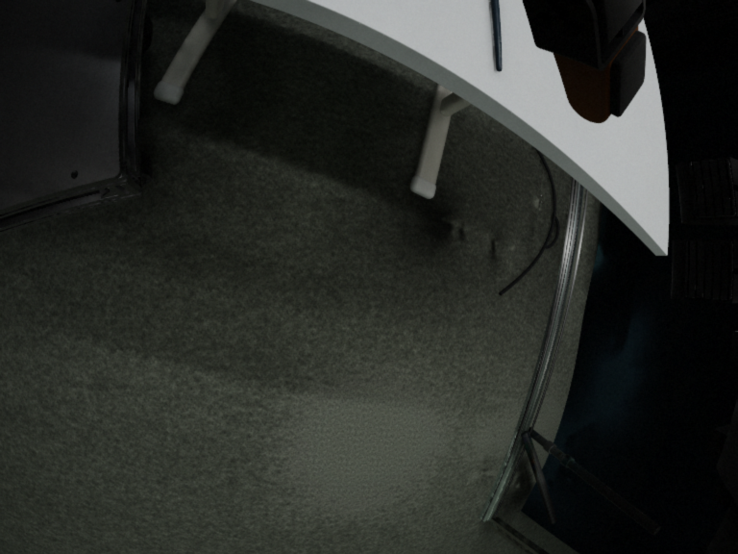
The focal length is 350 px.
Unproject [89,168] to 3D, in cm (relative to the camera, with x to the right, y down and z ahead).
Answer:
(-31.8, -12.3, 29.8)

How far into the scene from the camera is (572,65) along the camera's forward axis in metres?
0.074

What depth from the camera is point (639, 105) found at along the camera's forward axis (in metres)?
0.334

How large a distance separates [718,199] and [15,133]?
600 millimetres

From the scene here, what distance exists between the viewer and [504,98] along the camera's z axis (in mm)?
223

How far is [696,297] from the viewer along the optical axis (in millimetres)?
89

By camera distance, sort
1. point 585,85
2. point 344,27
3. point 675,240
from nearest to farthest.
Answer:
point 585,85 < point 675,240 < point 344,27

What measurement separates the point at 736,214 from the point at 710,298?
0.106ft

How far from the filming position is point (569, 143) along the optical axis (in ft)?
0.840

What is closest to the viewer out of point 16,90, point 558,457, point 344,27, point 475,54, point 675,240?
point 675,240

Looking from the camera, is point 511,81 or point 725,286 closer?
point 725,286

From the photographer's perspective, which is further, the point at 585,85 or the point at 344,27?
the point at 344,27

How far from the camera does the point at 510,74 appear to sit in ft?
0.743

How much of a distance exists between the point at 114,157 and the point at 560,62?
422 mm

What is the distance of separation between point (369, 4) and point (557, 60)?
0.526 ft

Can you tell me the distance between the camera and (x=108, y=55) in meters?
0.290

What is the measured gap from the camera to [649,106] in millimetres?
351

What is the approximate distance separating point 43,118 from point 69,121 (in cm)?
4.3

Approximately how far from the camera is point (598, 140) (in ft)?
0.913

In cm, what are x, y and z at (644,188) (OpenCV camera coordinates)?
(33.5, -10.7, 32.6)

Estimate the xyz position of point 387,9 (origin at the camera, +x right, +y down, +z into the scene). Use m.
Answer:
(0.012, -0.175, 0.183)

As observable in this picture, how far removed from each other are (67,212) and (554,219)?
1.362 meters

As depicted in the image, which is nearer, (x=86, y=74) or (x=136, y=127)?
(x=86, y=74)
